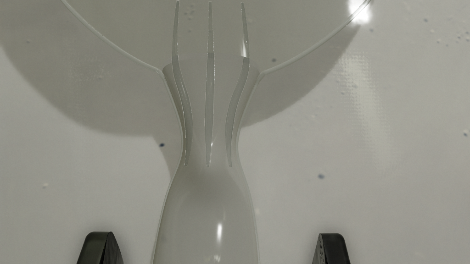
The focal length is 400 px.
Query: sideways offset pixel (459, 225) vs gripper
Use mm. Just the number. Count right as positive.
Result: +86
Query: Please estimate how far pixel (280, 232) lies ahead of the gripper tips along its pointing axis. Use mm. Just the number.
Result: 8
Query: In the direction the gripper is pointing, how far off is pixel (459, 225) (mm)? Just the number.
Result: 11
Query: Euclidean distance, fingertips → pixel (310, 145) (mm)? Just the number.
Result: 50
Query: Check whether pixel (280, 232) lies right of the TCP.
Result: Yes
